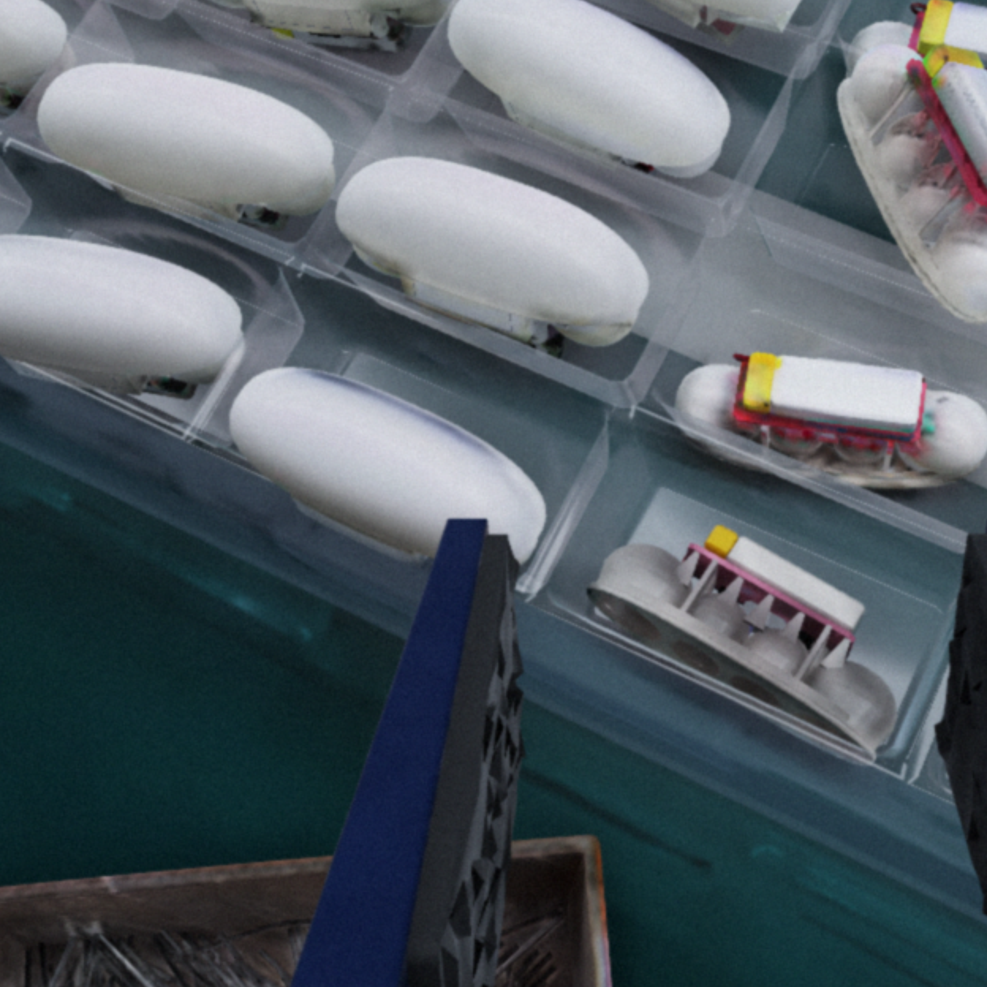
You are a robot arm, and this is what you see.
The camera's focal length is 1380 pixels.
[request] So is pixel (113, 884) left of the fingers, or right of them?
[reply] Looks like left.
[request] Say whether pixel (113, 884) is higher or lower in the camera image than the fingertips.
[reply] In the camera image, pixel (113, 884) appears lower than the fingertips.
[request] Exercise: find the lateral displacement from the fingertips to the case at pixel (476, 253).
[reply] Something like 3.8 cm to the left.
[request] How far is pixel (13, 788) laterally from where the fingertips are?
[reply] Close to 13.5 cm to the left.
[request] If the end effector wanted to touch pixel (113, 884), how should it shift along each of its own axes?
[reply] It's 9.7 cm to the left, 9.2 cm down and 6.1 cm forward in the gripper's frame.
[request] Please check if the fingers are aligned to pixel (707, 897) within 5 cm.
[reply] No.
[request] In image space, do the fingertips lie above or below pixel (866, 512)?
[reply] The fingertips appear below pixel (866, 512) in the 2D image.
